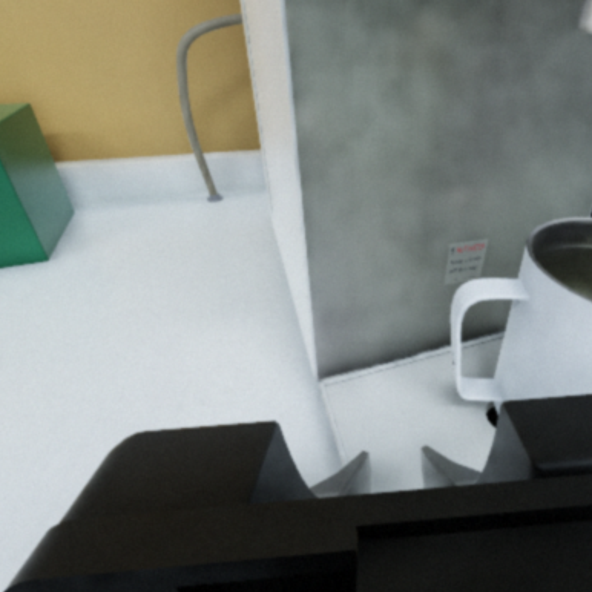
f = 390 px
Prompt: Please tell me whether pixel (505, 39) or pixel (376, 442) is farther from the camera.
Response: pixel (376, 442)

Prompt: Which object, pixel (63, 105) or pixel (367, 26), has more distance to the camera?
Response: pixel (63, 105)

Prompt: Guess how far pixel (263, 348) is from the lens. Give it in centimetres.
Response: 29.6 centimeters

Prompt: From the camera, how far is pixel (453, 281)? Give it in centimetres.
Response: 21.1 centimeters

Prompt: Quick one: depth of pixel (128, 321)? Give it in centimetres.
Response: 34.2 centimeters

Prompt: Straight-line distance, pixel (453, 281) to pixel (128, 321)? Give it in centimetres.
Response: 24.6 centimeters

